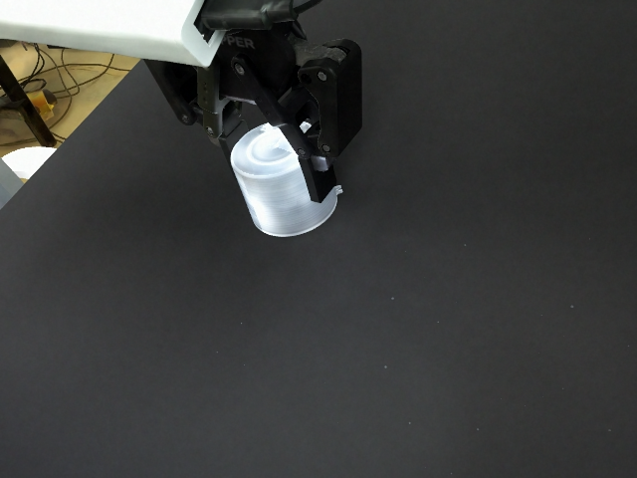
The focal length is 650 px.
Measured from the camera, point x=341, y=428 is 31cm away.
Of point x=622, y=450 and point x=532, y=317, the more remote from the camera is point x=532, y=317.
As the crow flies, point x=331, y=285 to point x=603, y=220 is 16cm.
